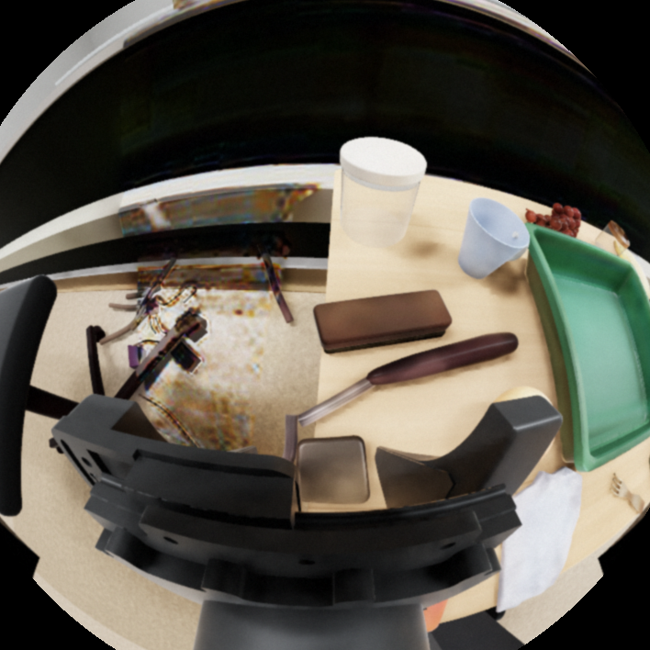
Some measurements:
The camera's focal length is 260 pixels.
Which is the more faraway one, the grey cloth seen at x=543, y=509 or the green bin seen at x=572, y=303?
The green bin is the farther one.
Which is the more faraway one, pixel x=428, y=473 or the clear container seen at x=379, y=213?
The clear container seen at x=379, y=213 is the farther one.
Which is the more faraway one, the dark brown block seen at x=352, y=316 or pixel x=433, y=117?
Pixel x=433, y=117 is the farther one.
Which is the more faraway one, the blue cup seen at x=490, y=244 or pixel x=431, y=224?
Pixel x=431, y=224 is the farther one.
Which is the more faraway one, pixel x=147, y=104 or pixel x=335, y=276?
Pixel x=147, y=104 is the farther one.
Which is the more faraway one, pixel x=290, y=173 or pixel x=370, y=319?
Pixel x=290, y=173 is the farther one.
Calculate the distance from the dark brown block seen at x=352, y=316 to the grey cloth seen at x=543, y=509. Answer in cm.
Best guess: 28.1 centimeters.
